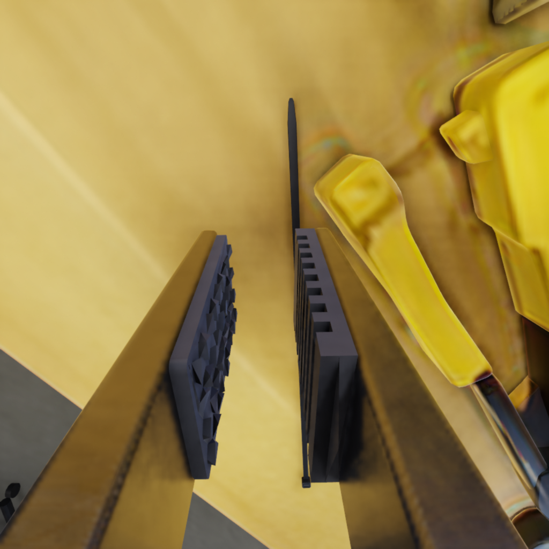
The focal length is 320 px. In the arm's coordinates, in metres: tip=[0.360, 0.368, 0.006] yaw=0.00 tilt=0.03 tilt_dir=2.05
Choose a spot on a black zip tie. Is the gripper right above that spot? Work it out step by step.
Black zip tie: pixel (291, 125)
Where the gripper would land: (269, 214)
Error right in the image ≈ 0.007 m
Error up in the image ≈ 0.029 m
Image right, in the arm's axes = (cos(yaw), sin(yaw)) = (cos(0.00), sin(0.00)) = (1.000, 0.000)
Image up, in the arm's axes = (-sin(yaw), cos(yaw)) = (0.000, 1.000)
Move = error right × image right + error up × image up = 0.007 × (1.000, 0.000) + 0.029 × (0.000, 1.000) = (0.007, 0.029) m
Target = tip + move = (0.360, 0.368) + (0.007, 0.029) = (0.367, 0.397) m
Length of the move = √(0.007² + 0.029²) = 0.030 m
Lined up (within 0.02 m)? 0.030 ≥ 0.02, so no
